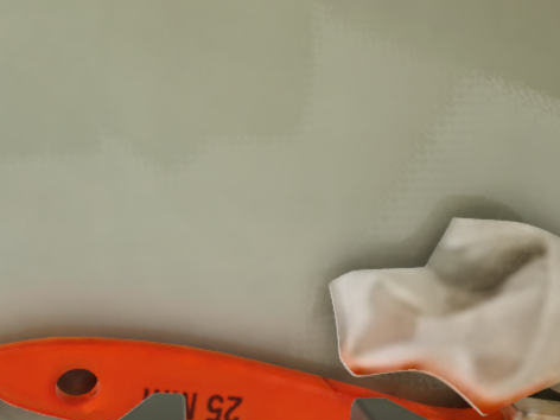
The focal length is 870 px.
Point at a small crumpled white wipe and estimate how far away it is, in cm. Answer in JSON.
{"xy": [527, 322], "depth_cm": 17.4}
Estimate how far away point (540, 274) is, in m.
0.176
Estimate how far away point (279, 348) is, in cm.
19.7
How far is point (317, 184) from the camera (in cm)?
18.5
